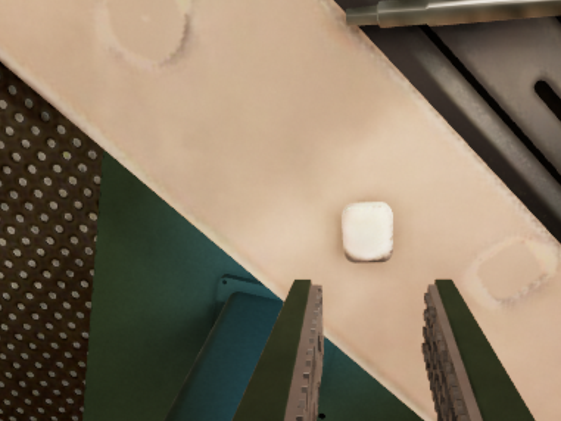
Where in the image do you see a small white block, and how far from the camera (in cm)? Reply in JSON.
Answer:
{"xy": [364, 221], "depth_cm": 16.3}

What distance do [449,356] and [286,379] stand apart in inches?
1.34

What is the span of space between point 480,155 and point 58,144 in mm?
1040

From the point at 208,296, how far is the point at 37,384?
72.8 centimetres

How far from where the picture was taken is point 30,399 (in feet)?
4.187

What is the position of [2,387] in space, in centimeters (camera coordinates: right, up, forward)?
(-63.6, -41.8, 127.6)

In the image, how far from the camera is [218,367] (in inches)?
22.40

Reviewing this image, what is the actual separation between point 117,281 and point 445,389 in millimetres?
732

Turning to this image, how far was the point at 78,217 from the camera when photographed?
3.657 feet

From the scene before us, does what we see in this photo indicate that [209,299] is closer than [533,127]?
No

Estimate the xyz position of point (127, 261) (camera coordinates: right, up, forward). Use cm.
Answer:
(-21.3, -7.5, 76.6)

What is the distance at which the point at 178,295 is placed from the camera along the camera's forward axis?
771 millimetres

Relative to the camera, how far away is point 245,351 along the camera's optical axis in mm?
605

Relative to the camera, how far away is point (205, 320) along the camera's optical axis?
0.777 meters

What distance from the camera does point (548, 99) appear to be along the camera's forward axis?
6.17 inches

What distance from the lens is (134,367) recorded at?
82.0 cm
